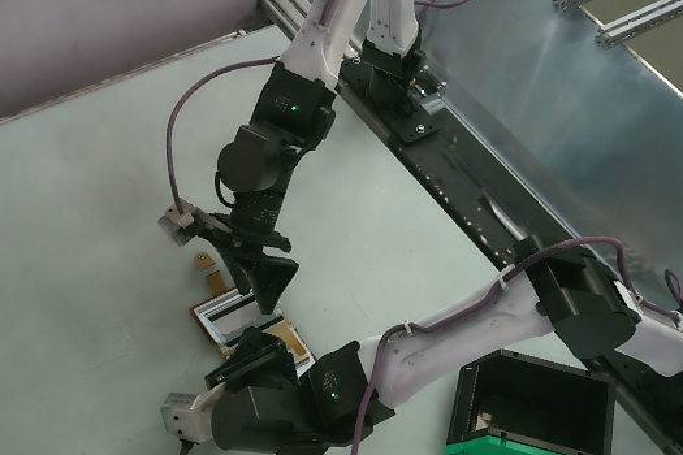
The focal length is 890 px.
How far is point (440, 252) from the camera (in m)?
1.262
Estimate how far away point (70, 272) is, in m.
1.200
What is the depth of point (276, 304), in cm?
114.9
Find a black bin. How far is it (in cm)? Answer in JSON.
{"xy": [576, 402], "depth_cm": 111.7}
